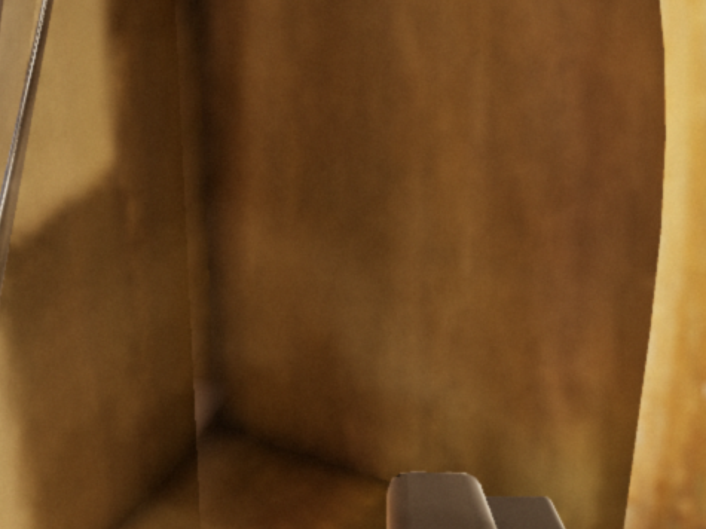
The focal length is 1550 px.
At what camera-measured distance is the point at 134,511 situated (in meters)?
0.376

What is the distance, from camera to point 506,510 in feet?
0.223

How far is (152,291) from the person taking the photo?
0.358 m

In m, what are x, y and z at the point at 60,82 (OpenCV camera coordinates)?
(-0.058, -0.036, 0.303)

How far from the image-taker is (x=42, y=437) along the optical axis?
32.9 centimetres

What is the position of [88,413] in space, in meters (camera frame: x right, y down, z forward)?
(-0.059, 0.033, 0.344)

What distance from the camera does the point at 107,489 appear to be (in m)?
0.361

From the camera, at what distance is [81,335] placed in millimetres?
333

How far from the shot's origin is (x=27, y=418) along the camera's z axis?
0.322 meters

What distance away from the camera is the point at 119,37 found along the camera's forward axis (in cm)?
31.9

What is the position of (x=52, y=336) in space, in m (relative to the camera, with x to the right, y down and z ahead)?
(-0.063, 0.015, 0.323)

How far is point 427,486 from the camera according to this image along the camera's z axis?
0.225 ft
